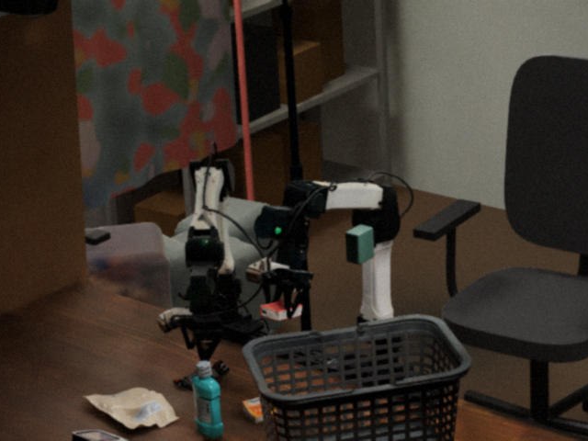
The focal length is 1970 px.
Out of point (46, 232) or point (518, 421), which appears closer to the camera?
point (518, 421)

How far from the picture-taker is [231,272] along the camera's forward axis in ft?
15.492

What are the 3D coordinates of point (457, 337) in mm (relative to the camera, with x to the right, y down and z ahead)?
(454, 324, 5435)

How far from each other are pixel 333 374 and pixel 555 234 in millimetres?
1639

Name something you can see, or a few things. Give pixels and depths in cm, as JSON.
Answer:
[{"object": "teal bottle", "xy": [208, 412], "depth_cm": 428.9}, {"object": "plastic bag package", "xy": [131, 404], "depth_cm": 444.4}, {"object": "red tissue pack", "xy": [269, 310], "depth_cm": 415.7}, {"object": "grey plastic basket", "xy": [447, 378], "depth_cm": 392.7}]

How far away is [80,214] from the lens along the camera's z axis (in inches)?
201.96

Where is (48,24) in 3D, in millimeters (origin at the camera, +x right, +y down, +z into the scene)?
(-608, -486, 4868)

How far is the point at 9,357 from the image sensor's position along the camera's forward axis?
4.769 m

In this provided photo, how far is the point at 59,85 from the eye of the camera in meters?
4.951

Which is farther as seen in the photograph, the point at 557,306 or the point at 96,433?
the point at 557,306

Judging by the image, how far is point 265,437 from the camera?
431.2cm

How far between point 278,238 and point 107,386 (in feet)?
2.358

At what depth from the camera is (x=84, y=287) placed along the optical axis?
514.6 cm

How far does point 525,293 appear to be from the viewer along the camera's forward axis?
5.584 meters

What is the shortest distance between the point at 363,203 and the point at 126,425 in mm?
718

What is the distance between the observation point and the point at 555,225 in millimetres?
5643

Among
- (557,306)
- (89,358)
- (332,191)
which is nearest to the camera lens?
(332,191)

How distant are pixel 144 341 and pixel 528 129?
56.57 inches
